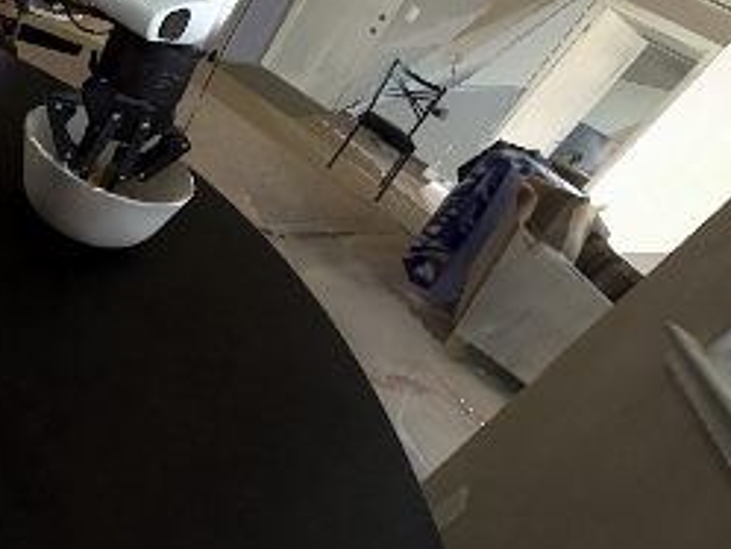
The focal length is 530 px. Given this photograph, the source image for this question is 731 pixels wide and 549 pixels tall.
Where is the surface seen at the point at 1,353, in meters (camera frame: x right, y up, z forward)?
(-0.233, -0.054, 0.298)

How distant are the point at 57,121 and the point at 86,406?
8.47 inches

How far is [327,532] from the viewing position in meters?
0.388

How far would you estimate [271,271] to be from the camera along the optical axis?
1.976 ft

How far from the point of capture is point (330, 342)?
1.870 ft

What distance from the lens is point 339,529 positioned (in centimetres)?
39.7

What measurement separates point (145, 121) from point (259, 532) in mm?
305

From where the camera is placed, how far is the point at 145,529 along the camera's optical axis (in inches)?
11.63

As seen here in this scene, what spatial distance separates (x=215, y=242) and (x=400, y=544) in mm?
321

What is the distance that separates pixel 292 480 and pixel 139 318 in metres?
0.164

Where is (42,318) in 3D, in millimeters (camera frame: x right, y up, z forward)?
(-232, -34, 339)

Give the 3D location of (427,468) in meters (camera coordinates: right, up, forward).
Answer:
(0.137, -0.574, 1.867)

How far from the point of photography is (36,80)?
58.5cm

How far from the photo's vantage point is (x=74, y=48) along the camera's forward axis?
2.769 feet

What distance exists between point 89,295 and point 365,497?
25.9 centimetres

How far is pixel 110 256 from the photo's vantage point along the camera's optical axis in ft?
1.425

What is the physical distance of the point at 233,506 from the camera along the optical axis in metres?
0.348
